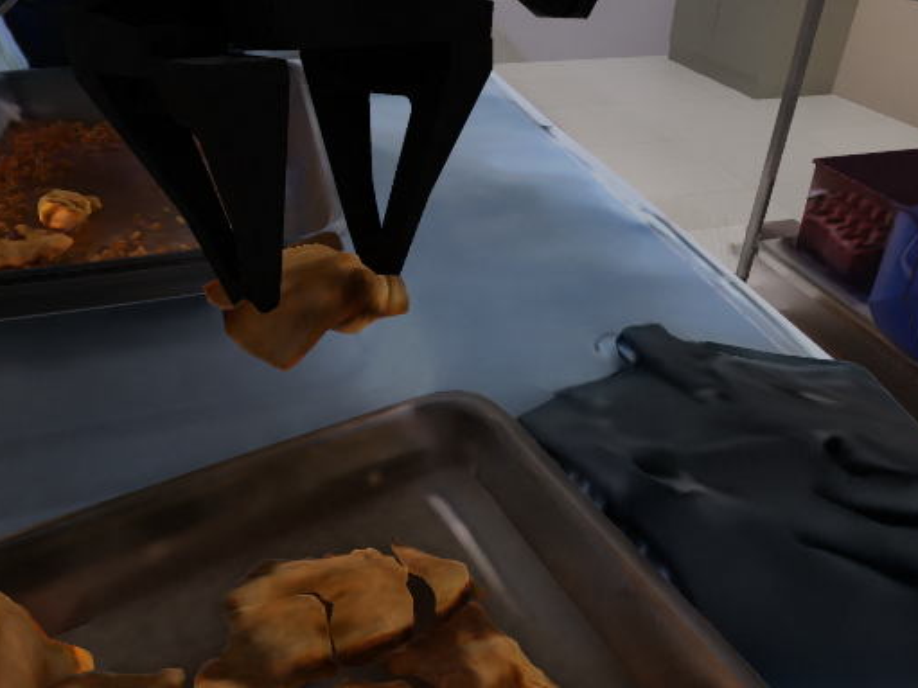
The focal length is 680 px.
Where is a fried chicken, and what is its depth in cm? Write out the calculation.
Location: (336, 302)
Endpoints: (228, 335), (370, 268)
Size in the image = √((370 − 228)² + (335 − 268)²) = 157 px
Actual size ≈ 4.3 cm
Distance from the camera = focal length × actual size ÷ size in the image = 680 × 4.3 ÷ 157 = 18.6 cm
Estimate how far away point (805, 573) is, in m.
0.213
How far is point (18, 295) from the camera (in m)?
0.348
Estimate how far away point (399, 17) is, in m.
0.165
